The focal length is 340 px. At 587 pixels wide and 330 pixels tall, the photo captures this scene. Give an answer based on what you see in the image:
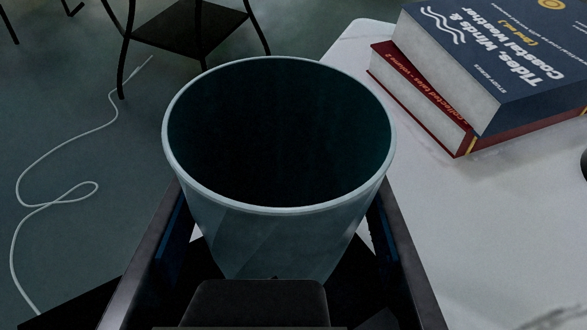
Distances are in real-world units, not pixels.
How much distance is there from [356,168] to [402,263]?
0.056 meters

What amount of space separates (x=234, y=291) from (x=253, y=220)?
1.71 inches

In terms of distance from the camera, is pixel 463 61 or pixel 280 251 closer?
pixel 280 251

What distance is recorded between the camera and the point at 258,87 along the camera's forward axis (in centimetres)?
16.0

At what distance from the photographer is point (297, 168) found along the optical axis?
7.73 inches

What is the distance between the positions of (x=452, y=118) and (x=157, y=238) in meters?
0.316

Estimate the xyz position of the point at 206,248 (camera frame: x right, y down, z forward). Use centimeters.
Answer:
(-6.8, 6.5, 26.6)

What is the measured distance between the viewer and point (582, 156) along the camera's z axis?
1.178ft

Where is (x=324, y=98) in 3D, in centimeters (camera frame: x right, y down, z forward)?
(1.4, -3.1, 16.0)

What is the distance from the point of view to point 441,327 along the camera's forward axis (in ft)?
0.315

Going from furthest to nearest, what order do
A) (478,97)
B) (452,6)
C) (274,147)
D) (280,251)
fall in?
(452,6)
(478,97)
(274,147)
(280,251)

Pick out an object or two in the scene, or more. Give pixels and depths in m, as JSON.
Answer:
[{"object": "cup", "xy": [299, 201], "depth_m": 0.214}]

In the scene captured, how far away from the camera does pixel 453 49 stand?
35.7cm

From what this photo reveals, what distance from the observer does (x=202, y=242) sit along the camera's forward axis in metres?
0.261

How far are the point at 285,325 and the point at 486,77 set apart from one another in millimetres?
350

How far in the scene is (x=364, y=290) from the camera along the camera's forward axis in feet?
0.828

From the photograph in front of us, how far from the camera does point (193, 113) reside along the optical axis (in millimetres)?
141

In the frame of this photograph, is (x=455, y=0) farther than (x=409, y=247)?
Yes
